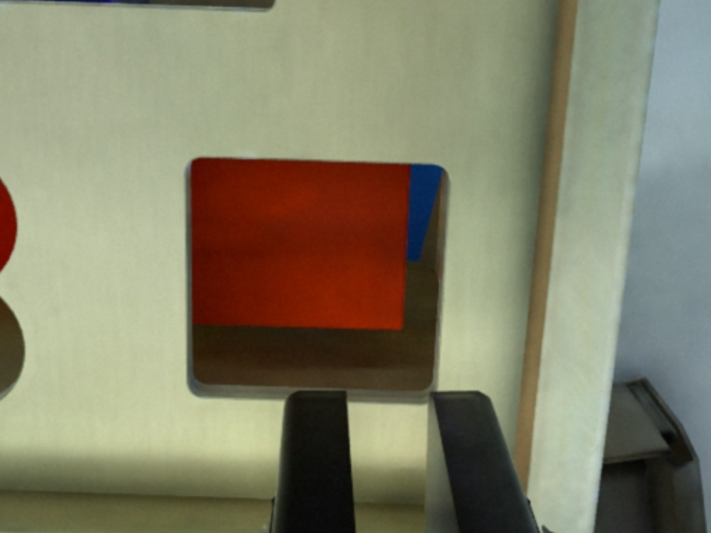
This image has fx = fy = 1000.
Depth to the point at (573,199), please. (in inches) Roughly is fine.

The depth is 5 in.

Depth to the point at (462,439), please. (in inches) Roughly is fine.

The depth is 4 in.

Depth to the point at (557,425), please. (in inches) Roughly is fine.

The depth is 5 in.

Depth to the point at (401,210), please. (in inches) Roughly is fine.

The depth is 6 in.

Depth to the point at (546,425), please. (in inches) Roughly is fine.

The depth is 5 in.

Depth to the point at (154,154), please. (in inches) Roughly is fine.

The depth is 5 in.

